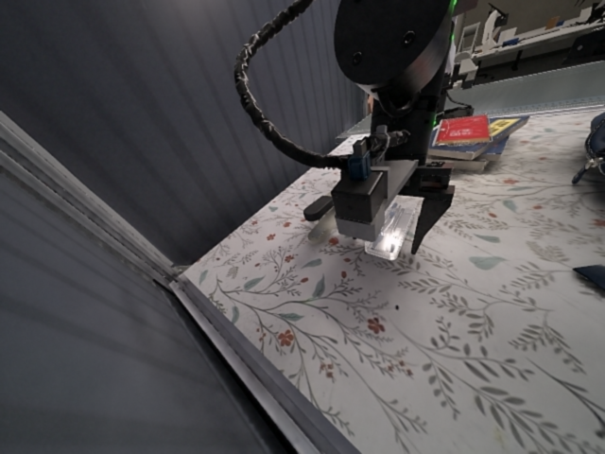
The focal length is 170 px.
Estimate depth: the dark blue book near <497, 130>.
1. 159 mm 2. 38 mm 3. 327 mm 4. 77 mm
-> 3.
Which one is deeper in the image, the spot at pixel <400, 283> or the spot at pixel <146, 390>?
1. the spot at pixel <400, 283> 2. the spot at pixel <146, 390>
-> 1.
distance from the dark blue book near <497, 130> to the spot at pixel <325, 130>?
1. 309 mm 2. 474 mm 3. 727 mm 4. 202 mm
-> 2.
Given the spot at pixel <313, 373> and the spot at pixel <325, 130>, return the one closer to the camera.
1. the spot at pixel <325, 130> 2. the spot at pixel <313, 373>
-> 2.
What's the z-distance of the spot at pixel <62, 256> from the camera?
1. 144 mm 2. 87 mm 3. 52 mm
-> 1.
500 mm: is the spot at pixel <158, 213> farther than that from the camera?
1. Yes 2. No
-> 2.
